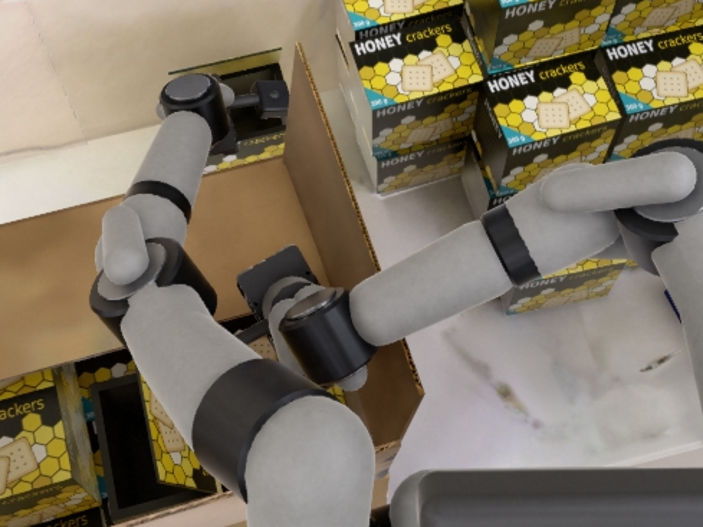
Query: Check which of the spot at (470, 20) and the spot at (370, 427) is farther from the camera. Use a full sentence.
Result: Between the spot at (470, 20) and the spot at (370, 427), the more distant from the lens is the spot at (470, 20).
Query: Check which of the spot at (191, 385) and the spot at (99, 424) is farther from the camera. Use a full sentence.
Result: Between the spot at (191, 385) and the spot at (99, 424), the more distant from the lens is the spot at (99, 424).
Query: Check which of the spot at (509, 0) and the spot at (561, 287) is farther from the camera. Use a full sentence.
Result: Between the spot at (509, 0) and the spot at (561, 287), the more distant from the lens is the spot at (561, 287).
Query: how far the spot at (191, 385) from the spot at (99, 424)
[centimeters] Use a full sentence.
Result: The distance separating the spot at (191, 385) and the spot at (99, 424) is roughly 36.6 centimeters.
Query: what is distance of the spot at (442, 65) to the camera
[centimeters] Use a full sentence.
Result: The z-distance from the camera to the spot at (442, 65) is 120.1 centimeters.
